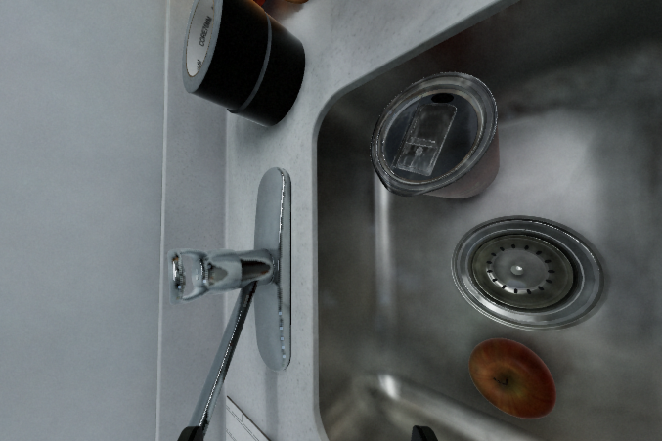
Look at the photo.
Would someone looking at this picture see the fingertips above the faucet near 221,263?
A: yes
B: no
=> B
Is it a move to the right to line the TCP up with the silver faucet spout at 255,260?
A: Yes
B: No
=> B
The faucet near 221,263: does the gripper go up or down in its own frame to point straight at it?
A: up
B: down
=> A
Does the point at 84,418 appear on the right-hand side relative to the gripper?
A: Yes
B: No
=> B
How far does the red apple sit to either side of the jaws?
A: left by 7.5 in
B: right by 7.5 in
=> B
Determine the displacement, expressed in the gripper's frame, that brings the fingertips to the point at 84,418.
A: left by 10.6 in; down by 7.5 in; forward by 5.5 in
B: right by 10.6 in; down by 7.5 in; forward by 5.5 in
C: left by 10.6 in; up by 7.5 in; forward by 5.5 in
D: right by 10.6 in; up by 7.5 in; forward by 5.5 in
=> A
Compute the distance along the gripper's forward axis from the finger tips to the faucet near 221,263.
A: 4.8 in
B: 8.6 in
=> A
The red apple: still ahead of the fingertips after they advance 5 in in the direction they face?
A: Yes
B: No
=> B
